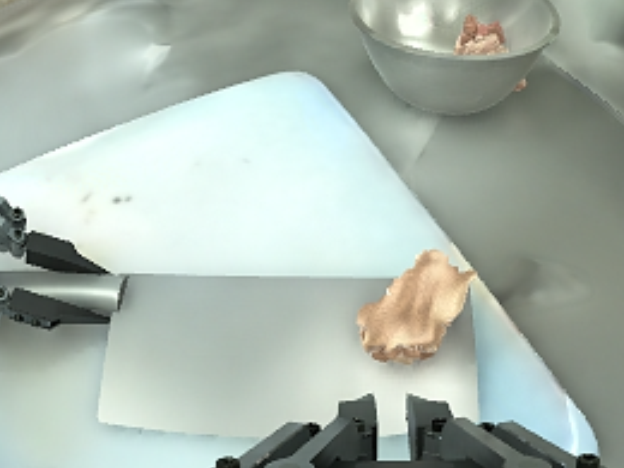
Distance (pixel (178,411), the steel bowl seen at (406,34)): 38.6 cm.
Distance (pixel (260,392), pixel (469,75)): 26.0 cm.
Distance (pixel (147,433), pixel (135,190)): 18.7 cm.
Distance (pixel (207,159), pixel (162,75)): 15.5 cm.
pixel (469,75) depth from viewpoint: 39.9 cm.
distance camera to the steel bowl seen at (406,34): 51.4 cm.
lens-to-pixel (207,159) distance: 42.9 cm.
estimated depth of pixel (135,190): 41.3 cm.
